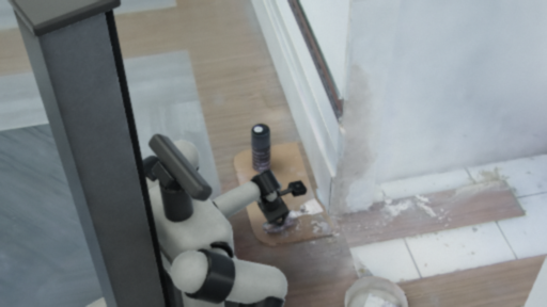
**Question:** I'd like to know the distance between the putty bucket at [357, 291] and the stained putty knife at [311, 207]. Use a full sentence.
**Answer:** Taking depth into account, the putty bucket at [357, 291] and the stained putty knife at [311, 207] are 0.30 m apart.

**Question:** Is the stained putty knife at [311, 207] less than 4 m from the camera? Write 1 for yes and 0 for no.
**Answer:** 1

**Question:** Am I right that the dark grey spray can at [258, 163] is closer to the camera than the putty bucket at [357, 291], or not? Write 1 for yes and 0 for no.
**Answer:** 0

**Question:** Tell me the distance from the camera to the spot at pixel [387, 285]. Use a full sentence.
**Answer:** Looking through the camera, the spot at pixel [387, 285] is about 2.07 m away.

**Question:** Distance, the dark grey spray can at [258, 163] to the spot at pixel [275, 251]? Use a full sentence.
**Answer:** The 3D distance between the dark grey spray can at [258, 163] and the spot at pixel [275, 251] comes to 0.33 m.

